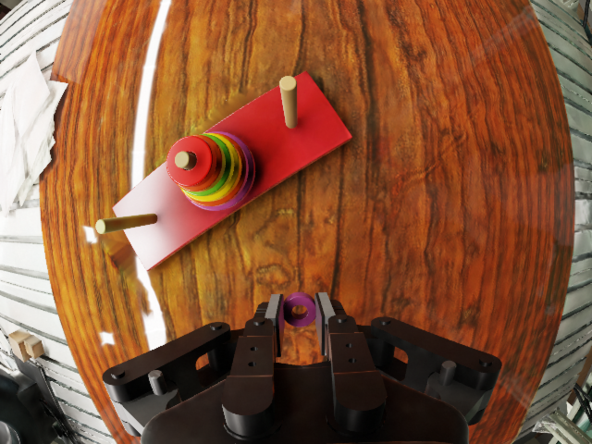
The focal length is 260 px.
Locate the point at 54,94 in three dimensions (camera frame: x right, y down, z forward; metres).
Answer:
(-0.248, -0.130, 0.164)

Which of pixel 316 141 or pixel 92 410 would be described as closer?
pixel 316 141

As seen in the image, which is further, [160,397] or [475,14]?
[475,14]

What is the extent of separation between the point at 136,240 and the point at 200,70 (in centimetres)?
14.1

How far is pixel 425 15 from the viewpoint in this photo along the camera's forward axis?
6.62 inches

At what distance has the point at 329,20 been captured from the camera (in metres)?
0.17

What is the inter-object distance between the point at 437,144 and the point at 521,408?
404mm

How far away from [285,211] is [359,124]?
3.28 inches

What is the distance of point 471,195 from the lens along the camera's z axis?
0.18m

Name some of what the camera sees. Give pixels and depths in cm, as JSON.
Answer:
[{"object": "small orange disc", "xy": [220, 166], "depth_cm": 12.6}, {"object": "small purple ring", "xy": [293, 317], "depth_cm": 14.7}, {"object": "red disc", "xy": [202, 146], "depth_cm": 11.7}, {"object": "white jagged sheet", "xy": [36, 170], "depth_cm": 17.1}]

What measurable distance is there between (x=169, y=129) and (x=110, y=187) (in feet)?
0.24

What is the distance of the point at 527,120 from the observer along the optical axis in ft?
0.58

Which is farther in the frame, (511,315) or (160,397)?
(511,315)

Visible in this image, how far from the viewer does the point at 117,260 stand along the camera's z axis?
0.612 ft

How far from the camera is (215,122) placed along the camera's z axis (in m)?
0.18

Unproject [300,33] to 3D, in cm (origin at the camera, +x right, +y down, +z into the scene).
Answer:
(0.3, -14.9, 17.1)

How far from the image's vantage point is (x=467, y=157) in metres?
0.18

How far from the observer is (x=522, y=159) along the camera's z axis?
18.1 centimetres
